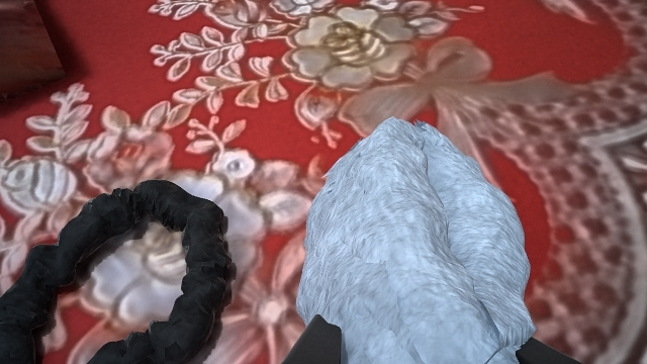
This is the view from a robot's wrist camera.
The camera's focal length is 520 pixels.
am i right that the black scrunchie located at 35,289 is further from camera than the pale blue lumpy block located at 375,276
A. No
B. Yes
B
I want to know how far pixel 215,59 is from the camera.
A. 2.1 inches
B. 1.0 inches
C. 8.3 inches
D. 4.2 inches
C
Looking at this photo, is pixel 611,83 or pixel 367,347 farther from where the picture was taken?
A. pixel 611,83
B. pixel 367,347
A
